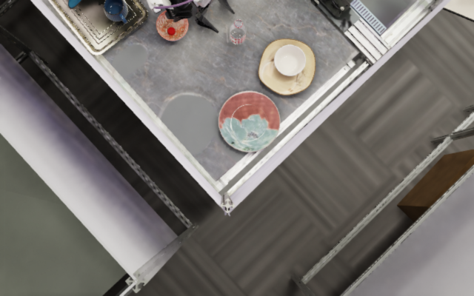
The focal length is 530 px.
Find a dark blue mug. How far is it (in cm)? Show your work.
Pixel: (116, 13)
Endpoints: (104, 11), (128, 11)
Span in the image = 128 - 104 = 24 px
Actual span ~ 8.4 cm
Depth = focal length * actual span / span in the image = 530 * 8.4 / 24 = 185.5 cm
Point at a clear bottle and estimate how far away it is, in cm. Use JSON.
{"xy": [238, 31], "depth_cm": 180.6}
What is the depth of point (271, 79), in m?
1.92
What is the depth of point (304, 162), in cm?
283.9
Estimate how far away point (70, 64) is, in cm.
286.2
